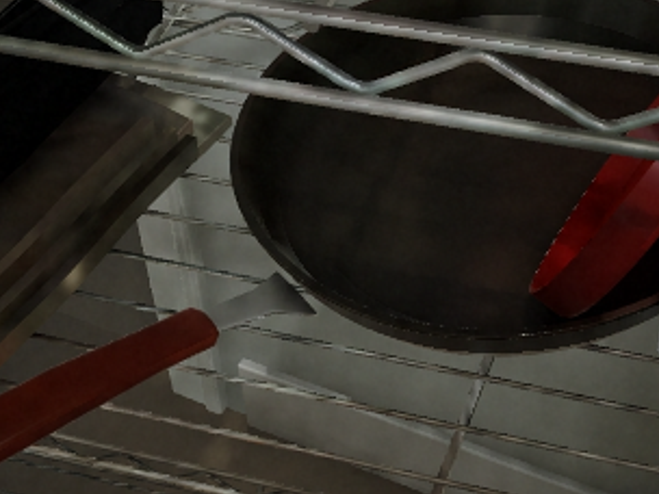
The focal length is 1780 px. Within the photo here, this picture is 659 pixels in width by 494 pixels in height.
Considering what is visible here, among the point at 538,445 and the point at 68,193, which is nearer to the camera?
the point at 538,445

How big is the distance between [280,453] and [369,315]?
932mm

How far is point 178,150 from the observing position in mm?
869

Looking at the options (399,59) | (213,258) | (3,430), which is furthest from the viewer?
(213,258)

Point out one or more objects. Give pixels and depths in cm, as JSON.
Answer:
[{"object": "red lid", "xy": [616, 196], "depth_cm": 82.8}, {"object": "wire rack", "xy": [363, 98], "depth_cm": 48.2}]

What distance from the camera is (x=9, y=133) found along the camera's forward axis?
84.9 cm

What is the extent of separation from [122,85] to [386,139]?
5.73 inches

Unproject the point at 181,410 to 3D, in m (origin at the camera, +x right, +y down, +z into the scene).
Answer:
(-0.143, 0.157, 1.715)

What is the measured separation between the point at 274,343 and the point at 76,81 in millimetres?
740

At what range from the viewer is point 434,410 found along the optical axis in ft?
5.06

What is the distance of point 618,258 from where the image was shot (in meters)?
0.69

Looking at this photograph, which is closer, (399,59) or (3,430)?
(3,430)

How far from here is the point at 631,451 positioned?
1441 millimetres

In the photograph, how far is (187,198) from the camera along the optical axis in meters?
1.52

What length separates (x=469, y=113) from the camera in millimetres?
474

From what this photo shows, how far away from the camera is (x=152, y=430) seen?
170.0cm

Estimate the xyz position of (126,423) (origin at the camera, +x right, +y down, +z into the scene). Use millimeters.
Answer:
(-194, 169, 1709)

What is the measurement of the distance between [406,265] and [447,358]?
673 millimetres
